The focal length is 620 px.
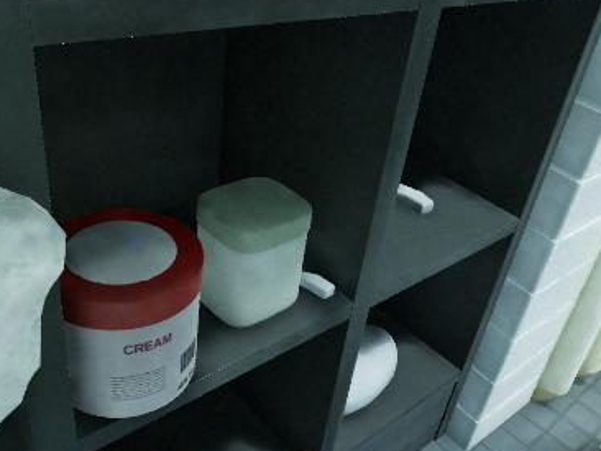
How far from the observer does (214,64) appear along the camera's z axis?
1.796 ft

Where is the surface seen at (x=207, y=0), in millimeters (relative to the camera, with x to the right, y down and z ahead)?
(-41, -101, 285)

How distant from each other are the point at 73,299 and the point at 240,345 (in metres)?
0.151

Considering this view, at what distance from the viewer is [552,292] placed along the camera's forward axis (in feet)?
2.441

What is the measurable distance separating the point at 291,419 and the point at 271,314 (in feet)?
0.689

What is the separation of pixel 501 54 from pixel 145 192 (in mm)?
375

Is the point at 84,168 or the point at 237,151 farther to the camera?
the point at 237,151

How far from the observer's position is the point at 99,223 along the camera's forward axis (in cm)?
38.9

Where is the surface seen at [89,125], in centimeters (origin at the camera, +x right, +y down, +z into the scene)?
(-16.4, -7.8, 49.9)

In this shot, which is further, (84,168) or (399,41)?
(84,168)

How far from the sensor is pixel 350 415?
0.708 metres

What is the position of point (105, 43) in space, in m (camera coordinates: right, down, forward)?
(-0.144, -0.135, 0.475)

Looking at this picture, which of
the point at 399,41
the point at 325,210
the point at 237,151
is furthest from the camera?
the point at 237,151

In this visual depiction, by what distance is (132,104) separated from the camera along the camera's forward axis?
514 millimetres

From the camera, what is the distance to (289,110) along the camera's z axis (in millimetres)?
504

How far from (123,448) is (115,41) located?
40.1 cm

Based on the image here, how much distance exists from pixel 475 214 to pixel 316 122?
0.838 ft

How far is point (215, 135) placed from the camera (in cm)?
58.7

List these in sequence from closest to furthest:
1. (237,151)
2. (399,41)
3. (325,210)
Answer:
1. (399,41)
2. (325,210)
3. (237,151)

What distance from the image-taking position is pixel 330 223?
504 millimetres

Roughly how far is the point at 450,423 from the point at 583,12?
56.7cm

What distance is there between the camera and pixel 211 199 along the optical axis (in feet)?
1.467
